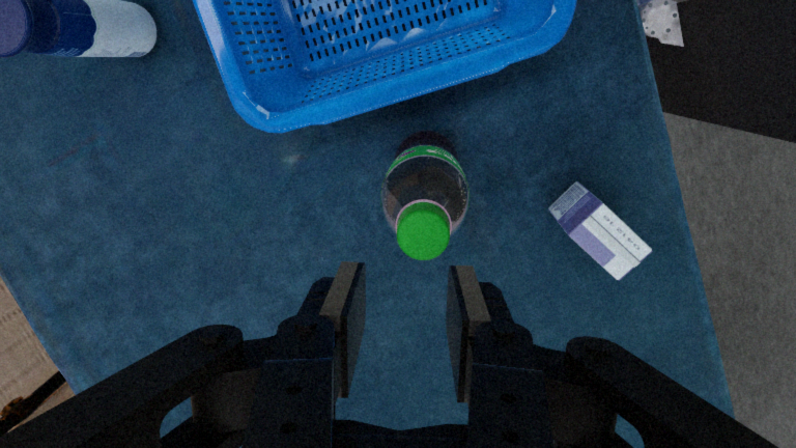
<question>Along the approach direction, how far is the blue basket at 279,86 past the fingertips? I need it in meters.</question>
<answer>0.325 m</answer>
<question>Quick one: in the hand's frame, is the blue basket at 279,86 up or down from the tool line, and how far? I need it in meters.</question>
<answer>up: 0.044 m</answer>
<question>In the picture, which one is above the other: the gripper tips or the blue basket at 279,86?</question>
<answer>the blue basket at 279,86</answer>
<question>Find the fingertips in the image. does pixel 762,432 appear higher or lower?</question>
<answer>lower</answer>
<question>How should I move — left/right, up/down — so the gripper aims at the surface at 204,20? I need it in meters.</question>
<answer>left: 0.155 m, up: 0.094 m</answer>
